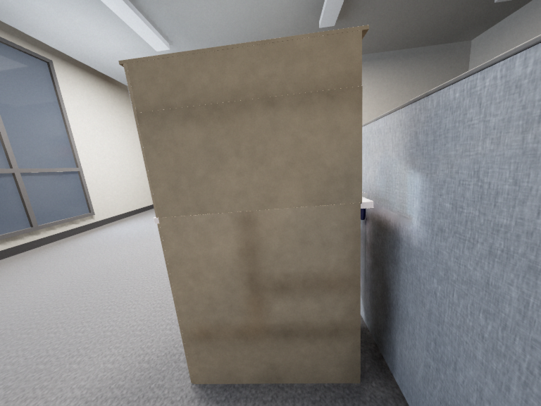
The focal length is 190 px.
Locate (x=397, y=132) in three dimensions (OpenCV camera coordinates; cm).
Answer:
(35.9, -20.0, 53.0)

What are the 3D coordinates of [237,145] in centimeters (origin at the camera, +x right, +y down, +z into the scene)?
(-9.0, -15.8, 51.8)

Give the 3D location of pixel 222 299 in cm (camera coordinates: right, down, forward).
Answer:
(-15.6, 31.6, 61.7)

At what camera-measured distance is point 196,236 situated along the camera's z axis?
57.9 centimetres

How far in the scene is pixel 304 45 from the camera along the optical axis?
18.30 inches

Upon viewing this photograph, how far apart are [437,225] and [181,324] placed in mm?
805

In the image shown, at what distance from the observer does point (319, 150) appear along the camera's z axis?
50.9 centimetres

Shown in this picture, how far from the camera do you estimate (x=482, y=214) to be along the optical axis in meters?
0.32

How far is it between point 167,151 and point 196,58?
0.837 ft

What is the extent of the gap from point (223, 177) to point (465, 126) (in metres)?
0.53

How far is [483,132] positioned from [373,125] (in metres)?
0.39

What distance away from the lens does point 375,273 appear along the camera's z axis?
73.9 cm

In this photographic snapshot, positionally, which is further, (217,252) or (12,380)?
(12,380)

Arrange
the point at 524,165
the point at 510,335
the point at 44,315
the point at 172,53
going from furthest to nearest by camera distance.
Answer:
the point at 44,315 → the point at 172,53 → the point at 510,335 → the point at 524,165

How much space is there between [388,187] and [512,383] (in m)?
0.45

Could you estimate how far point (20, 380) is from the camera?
0.77 m

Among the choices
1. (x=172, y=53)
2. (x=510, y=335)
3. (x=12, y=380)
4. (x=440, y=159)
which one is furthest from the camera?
(x=12, y=380)

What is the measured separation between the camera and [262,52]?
47.3 cm

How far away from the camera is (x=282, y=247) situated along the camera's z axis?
0.57m

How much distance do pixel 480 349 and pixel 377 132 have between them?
58.9 centimetres

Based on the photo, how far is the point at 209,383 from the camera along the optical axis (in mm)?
691

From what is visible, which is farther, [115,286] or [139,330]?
[115,286]

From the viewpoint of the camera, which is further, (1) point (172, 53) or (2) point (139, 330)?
(2) point (139, 330)
